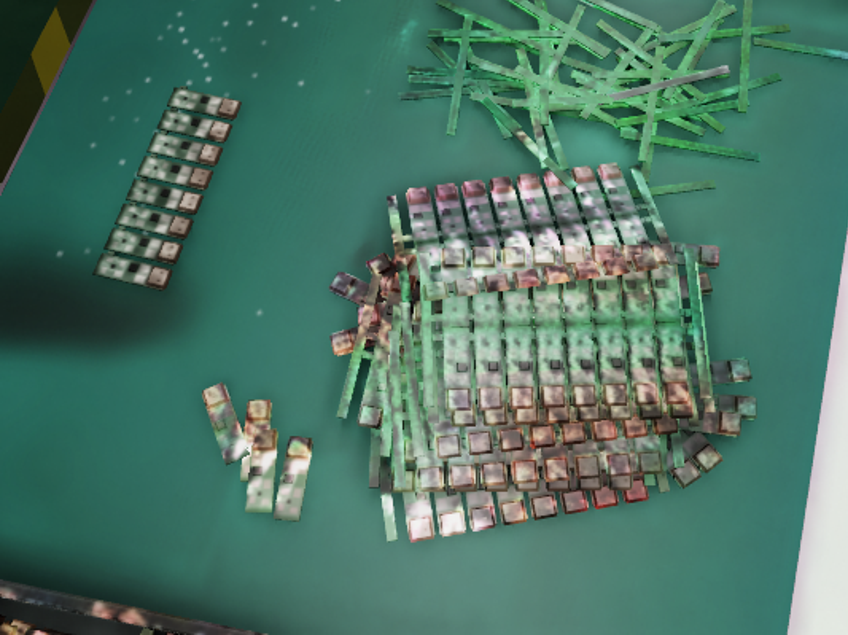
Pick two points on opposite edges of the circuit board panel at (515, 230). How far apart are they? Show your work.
Real size ~ 11.0 cm
Edges: (394, 248), (657, 211)
Apparent size = sqrt((657 - 394)**2 + (248 - 211)**2) = 266 px
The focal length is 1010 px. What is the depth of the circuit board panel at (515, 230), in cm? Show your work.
Distance = focal length * real size / apparent size = 1010 * 11.0 / 266 = 41.8 cm
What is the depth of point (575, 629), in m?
0.37
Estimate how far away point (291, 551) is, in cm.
38.5
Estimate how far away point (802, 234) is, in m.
0.43
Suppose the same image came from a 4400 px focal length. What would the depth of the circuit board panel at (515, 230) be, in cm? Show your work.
Distance = focal length * real size / apparent size = 4400 * 11.0 / 266 = 182.0 cm
